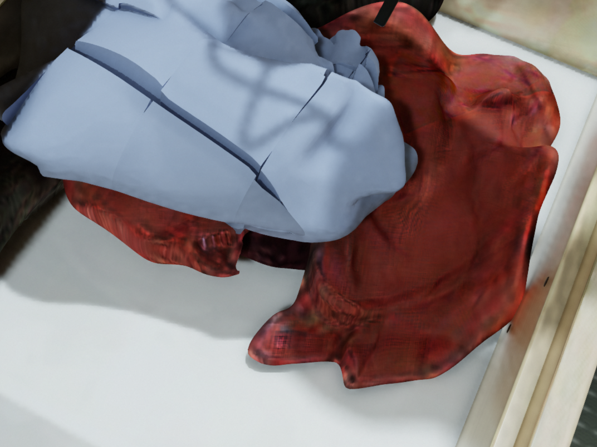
<question>Between the blue shirt at (180, 117) and point (243, 241), which is nearer the lens?</question>
<answer>the blue shirt at (180, 117)</answer>
<question>What depth does the camera see point (551, 312) at? A rough figure will do. Don't use digits.</question>
<answer>eighteen inches</answer>
<question>How far away does point (79, 354) sit from the point where this was shot? A rough figure will do. Don't use digits.</question>
<answer>twenty-three inches</answer>
